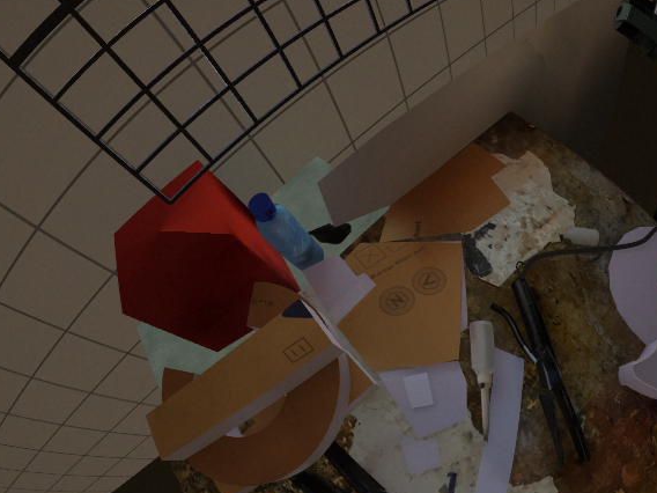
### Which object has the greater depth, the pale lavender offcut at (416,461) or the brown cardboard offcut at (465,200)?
The brown cardboard offcut is deeper.

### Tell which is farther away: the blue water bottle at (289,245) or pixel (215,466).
Looks like the blue water bottle at (289,245).

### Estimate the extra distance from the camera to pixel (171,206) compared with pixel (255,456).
Roughly 5.2 inches.

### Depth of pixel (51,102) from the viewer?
10.0 inches or so.

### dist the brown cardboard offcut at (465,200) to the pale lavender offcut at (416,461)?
Roughly 17.1 inches.

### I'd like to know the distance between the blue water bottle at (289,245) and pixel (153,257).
Looks like 9.1 inches.

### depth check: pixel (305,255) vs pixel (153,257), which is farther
pixel (305,255)

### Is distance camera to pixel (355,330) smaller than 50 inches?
Yes.

